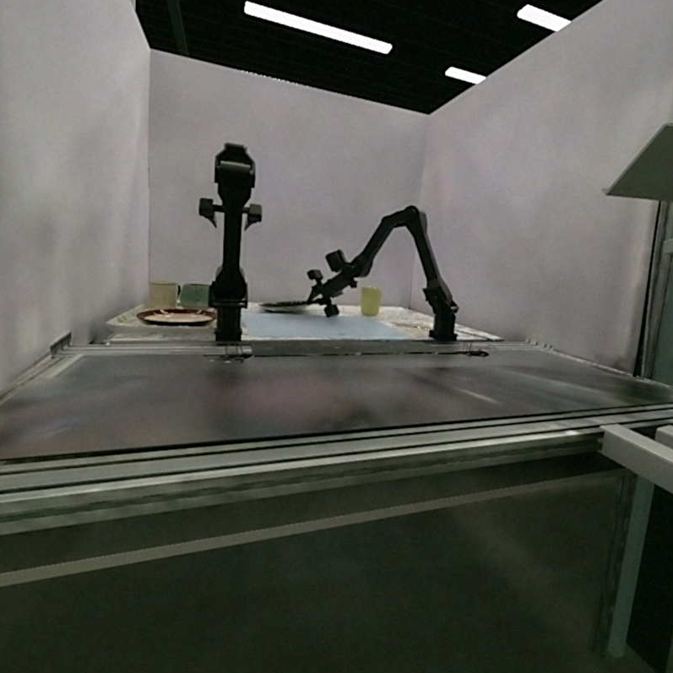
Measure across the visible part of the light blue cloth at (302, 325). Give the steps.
Physical span ≈ 46.6 cm
Edge pixels: (245, 324), (391, 328)
Span in the image = sqrt((391 - 245)^2 + (328 - 324)^2) = 146 px
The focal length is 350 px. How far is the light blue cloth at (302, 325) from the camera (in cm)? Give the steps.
Distance = focal length * physical span / span in the image = 350 * 46.6 / 146 = 111.7 cm
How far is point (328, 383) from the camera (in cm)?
61.6
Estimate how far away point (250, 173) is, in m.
0.740
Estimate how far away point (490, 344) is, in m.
1.065
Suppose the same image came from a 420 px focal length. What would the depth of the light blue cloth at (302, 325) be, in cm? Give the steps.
Distance = focal length * physical span / span in the image = 420 * 46.6 / 146 = 134.1 cm
